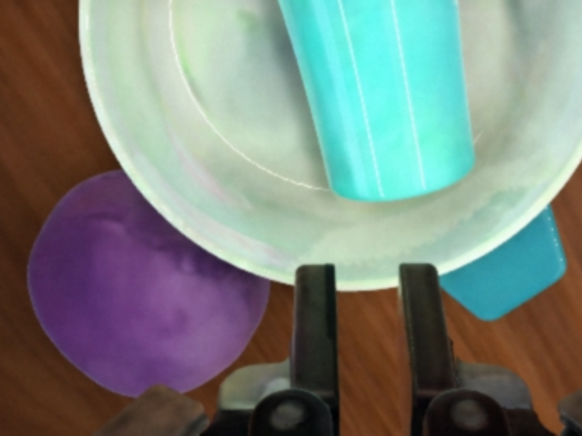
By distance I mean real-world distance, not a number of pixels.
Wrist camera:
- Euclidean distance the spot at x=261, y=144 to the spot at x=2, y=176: 8 cm
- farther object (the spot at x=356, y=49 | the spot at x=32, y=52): the spot at x=32, y=52
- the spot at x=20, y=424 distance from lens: 31 cm
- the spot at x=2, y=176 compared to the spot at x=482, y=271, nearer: the spot at x=482, y=271
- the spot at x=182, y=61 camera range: 27 cm
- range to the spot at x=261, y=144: 27 cm
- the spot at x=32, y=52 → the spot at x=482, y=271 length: 15 cm
